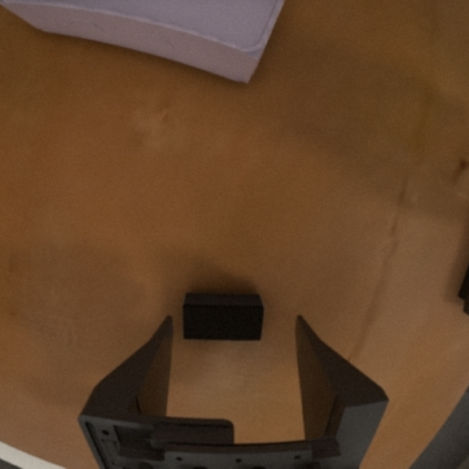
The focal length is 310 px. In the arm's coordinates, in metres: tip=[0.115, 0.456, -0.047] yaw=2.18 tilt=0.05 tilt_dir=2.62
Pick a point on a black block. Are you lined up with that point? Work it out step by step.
Black block: at (208, 325)
Going straight down, the gripper lands at: (233, 318)
Error right in the picture ≈ -0.016 m
Error up in the picture ≈ -0.005 m
Picture right, in the arm's axes = (cos(yaw), sin(yaw)) = (cos(2.18), sin(2.18)) = (-0.572, 0.820)
Picture up, in the arm's axes = (-sin(yaw), cos(yaw)) = (-0.820, -0.572)
Move = error right · picture right + error up · picture up = -0.016 · (-0.572, 0.820) + (-0.005) · (-0.820, -0.572) = (0.013, -0.010) m
Target = tip + move = (0.115, 0.456) + (0.013, -0.010) = (0.128, 0.446) m
Distance to move = √(0.013² + (-0.010)²) = 0.016 m
Lined up (within 0.02 m)? 0.016 < 0.02, so yes
